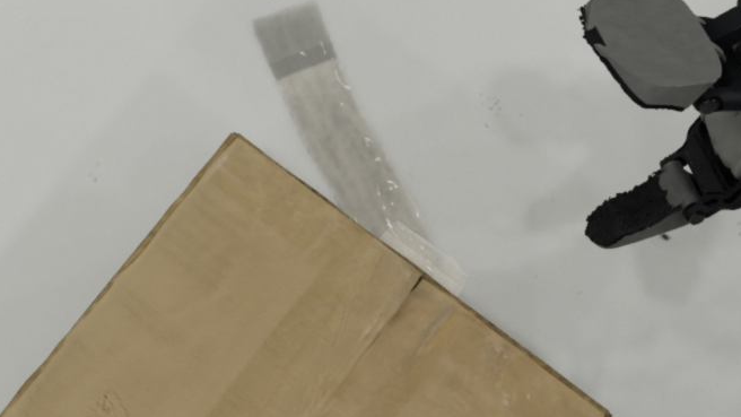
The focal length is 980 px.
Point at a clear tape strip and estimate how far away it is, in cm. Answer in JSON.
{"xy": [356, 151], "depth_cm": 65.8}
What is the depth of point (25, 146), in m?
0.640
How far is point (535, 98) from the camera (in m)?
0.684
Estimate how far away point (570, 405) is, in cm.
48.4
